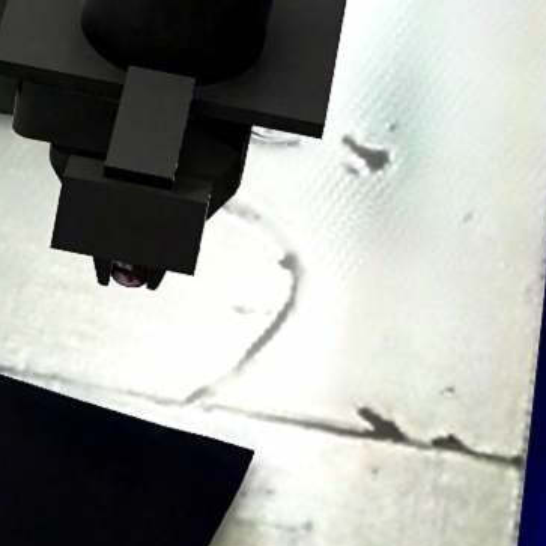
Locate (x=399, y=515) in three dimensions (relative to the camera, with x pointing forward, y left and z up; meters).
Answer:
(1.251, -0.041, -0.078)

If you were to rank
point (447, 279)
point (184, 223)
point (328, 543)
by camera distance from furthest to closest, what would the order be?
point (447, 279) → point (328, 543) → point (184, 223)

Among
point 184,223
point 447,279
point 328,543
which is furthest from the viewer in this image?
point 447,279

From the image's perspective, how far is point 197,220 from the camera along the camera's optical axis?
110.8cm

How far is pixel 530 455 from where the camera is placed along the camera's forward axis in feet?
7.870

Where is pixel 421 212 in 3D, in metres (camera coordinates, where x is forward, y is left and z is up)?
(1.370, -0.052, 0.021)

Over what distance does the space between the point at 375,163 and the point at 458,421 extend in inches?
5.31

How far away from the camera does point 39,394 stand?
49.39 inches

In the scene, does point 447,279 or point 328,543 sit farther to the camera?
point 447,279

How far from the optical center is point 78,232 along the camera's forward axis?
1.111m

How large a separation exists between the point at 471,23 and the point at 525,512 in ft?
3.106

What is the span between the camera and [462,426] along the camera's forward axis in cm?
128.8

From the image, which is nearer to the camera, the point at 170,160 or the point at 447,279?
the point at 170,160

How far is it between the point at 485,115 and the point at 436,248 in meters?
0.082

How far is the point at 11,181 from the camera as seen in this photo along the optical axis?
1.351 m

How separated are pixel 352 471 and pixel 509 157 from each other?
184 mm

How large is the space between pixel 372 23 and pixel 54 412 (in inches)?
10.53

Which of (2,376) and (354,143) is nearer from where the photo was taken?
(2,376)

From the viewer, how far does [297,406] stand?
4.210 ft

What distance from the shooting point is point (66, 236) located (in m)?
1.111

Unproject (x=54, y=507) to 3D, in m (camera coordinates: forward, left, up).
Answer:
(1.216, 0.068, -0.073)

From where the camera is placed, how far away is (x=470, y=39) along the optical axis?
145.2 cm

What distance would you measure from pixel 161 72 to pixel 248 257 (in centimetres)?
20.1
